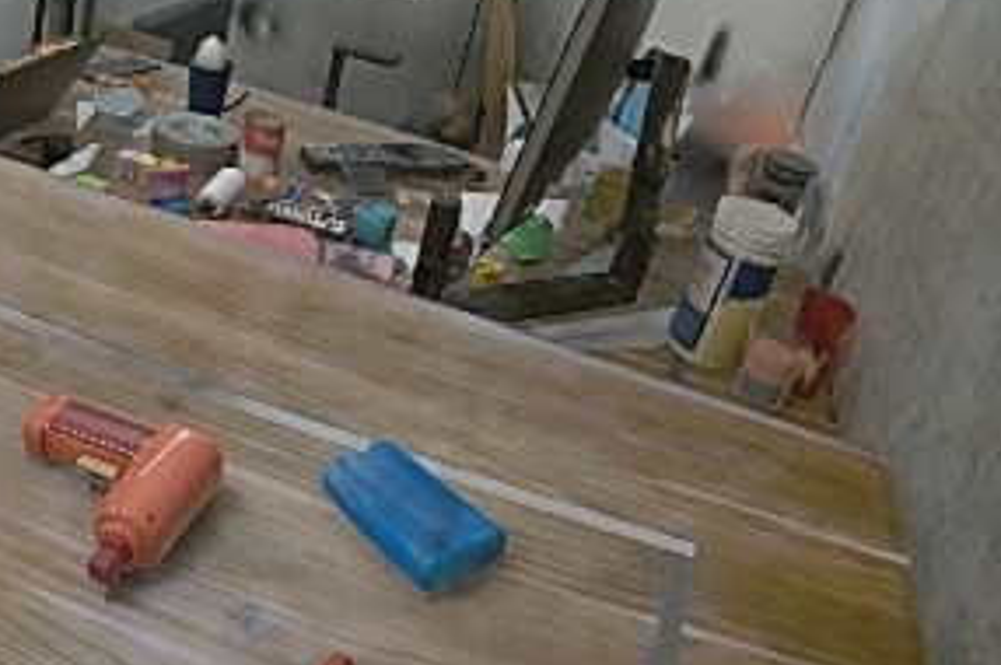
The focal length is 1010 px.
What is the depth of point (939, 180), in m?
1.189
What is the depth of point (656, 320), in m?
1.379
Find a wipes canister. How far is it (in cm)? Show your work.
Pixel: (747, 260)
Opposite edges: (693, 363), (764, 203)
Apparent span = sqrt((764 - 693)^2 + (363 - 203)^2) = 175 px
Physical span ≈ 22.7 cm
Depth = focal length * physical span / apparent span = 1010 * 22.7 / 175 = 131.0 cm
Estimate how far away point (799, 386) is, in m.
1.297
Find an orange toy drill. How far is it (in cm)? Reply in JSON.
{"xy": [145, 516], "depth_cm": 60.1}
